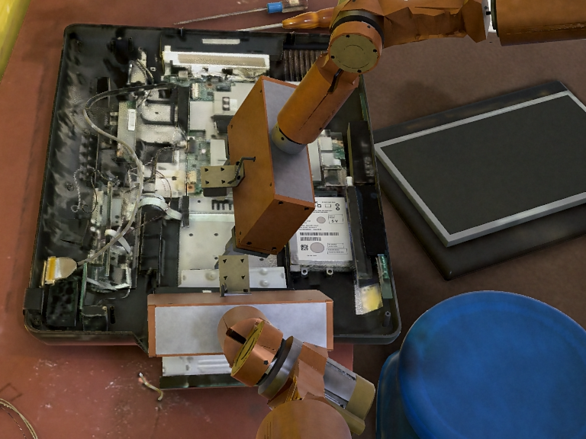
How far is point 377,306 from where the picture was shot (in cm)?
113.6

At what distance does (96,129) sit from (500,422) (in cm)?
61.0

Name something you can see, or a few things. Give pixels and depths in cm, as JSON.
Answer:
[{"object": "orange handled screwdriver", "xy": [317, 20], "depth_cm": 145.9}]

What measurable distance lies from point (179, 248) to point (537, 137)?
1046mm

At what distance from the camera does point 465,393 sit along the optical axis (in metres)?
1.409

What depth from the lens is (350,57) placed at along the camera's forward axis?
97.7 centimetres

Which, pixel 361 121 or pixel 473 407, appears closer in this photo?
pixel 361 121

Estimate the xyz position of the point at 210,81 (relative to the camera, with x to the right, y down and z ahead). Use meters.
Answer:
(-0.100, -0.168, 1.354)

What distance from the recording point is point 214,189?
1.104 m

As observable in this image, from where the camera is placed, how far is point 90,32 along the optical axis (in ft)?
4.522

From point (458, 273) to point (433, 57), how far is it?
572 millimetres

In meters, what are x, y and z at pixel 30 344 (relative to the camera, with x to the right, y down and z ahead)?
(-0.260, 0.123, 1.098)

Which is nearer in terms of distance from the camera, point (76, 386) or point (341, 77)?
point (341, 77)

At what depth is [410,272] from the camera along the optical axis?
183.0cm

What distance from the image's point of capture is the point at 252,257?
46.55 inches

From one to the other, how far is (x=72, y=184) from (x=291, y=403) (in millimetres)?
625

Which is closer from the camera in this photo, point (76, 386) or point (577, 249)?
point (76, 386)

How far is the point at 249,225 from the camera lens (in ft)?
3.465
